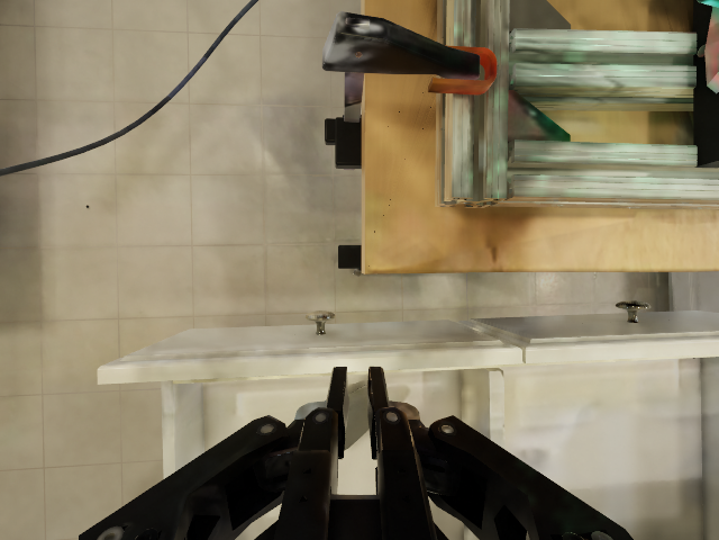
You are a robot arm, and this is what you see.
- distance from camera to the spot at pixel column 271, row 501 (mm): 116
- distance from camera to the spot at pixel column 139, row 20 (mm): 1080
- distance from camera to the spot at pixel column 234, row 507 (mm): 114
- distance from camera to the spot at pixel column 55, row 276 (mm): 1059
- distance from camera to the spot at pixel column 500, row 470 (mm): 100
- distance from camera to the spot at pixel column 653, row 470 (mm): 443
